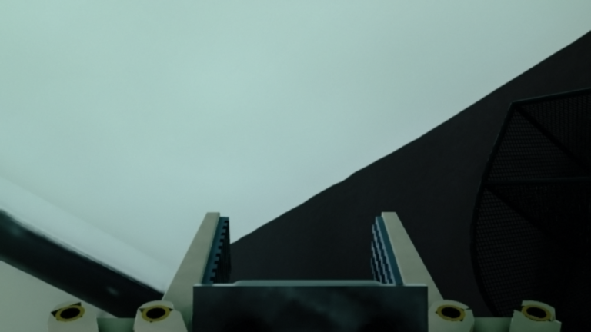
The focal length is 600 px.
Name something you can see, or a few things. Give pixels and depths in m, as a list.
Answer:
- black mesh pen holder (557, 180): 0.323 m

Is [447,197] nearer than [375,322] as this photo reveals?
No

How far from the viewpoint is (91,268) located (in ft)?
3.09

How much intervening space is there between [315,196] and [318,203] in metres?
0.02

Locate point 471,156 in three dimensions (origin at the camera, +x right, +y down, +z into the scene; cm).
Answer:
(16.3, -0.9, 55.9)

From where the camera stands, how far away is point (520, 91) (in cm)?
55.3

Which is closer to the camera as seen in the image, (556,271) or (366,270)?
(556,271)

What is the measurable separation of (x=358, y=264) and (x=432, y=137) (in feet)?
0.50

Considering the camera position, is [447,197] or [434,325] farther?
[447,197]

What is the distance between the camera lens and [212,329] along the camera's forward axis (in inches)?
2.72

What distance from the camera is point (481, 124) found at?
573 millimetres

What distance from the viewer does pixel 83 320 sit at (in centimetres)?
12.7

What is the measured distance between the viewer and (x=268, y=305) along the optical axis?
69mm

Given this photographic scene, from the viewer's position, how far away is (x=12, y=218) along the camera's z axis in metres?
0.90

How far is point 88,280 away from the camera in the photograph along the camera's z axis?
929 millimetres

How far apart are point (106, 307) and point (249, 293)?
3.048ft

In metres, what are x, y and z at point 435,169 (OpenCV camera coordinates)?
(0.137, 0.003, 0.593)
